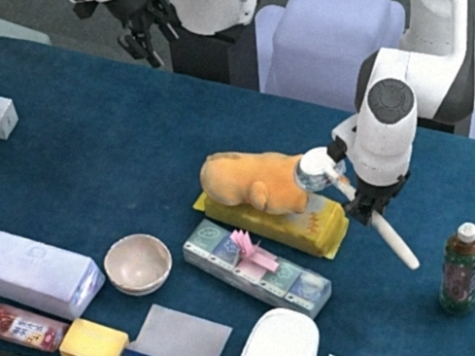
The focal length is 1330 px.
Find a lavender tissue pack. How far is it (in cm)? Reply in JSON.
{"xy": [30, 283], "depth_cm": 237.2}
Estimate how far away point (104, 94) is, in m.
2.72
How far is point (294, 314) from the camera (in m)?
2.25
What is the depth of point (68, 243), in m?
2.52
